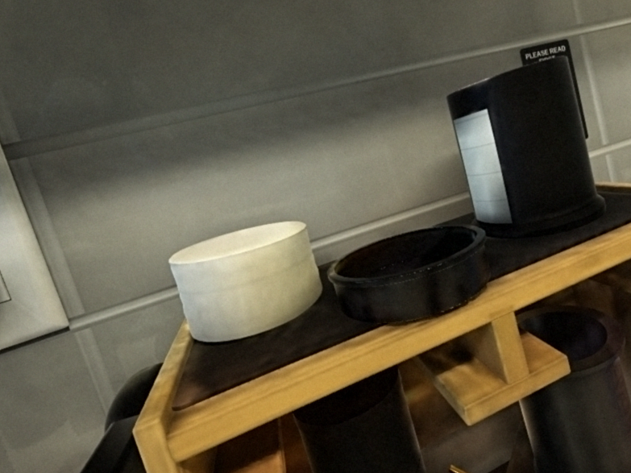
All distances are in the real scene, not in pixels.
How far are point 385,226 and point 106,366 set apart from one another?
192 mm

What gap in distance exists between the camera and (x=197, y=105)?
0.256 m

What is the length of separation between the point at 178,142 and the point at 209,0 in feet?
0.300

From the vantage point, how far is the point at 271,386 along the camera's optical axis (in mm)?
145

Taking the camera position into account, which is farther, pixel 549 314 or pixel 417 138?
pixel 417 138

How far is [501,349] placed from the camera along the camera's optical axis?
152 mm

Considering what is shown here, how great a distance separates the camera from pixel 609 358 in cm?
18.6

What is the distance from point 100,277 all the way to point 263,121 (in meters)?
0.134

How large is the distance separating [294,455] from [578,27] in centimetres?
37.5

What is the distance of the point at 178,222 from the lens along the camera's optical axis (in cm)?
26.8

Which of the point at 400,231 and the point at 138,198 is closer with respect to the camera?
the point at 138,198

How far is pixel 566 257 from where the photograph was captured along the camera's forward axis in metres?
0.155

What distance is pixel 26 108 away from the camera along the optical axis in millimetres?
248

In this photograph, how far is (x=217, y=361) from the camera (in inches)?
6.81

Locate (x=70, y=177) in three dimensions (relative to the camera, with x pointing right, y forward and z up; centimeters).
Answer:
(-13.8, 25.7, 3.8)

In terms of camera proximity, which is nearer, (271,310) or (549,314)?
(271,310)

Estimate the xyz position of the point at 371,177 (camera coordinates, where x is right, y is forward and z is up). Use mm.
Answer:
(42, 275, 44)
